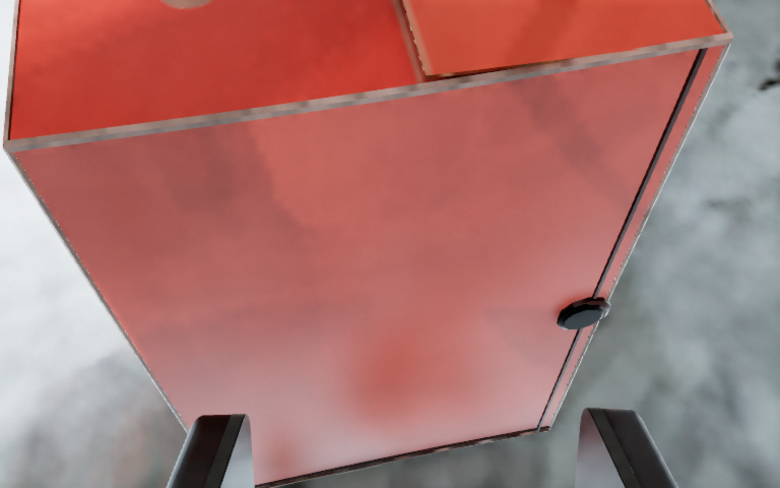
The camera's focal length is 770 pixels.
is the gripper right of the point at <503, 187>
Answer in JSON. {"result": false}
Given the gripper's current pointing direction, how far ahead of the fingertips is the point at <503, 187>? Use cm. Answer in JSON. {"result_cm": 3.9}
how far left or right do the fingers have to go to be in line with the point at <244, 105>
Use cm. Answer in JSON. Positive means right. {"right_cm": -2.5}
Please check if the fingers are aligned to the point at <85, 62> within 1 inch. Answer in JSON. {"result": false}
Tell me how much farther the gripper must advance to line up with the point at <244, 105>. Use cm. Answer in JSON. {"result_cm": 1.8}
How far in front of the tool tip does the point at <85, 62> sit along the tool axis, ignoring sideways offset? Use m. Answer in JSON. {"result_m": 0.025}
